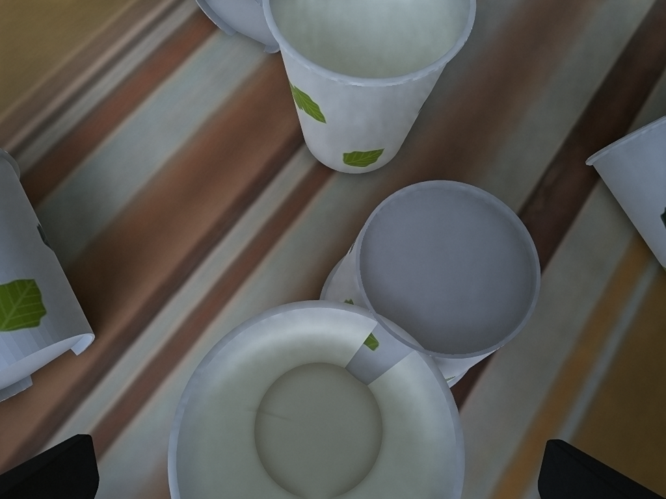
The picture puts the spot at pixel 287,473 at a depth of 184 mm.
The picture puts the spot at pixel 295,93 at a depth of 186 mm.
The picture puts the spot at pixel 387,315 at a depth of 130 mm.
